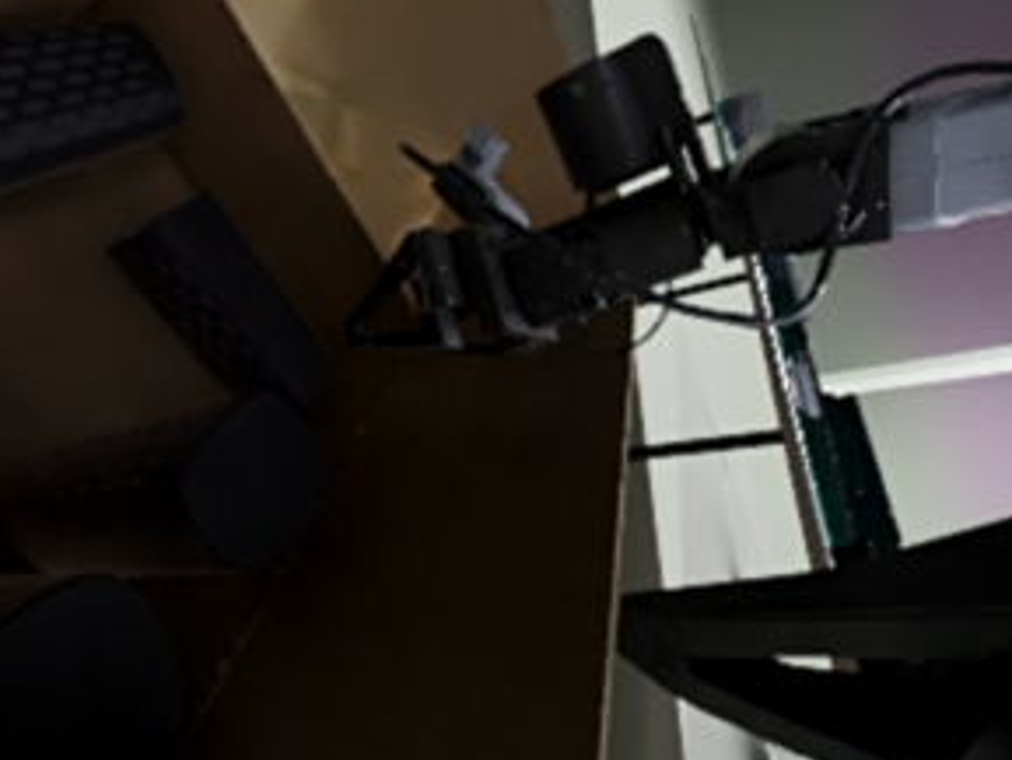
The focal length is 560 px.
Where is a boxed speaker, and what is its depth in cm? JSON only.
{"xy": [208, 520], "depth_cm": 29.6}
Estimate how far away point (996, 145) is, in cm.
23.1
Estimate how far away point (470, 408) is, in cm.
43.4
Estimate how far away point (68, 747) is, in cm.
22.5
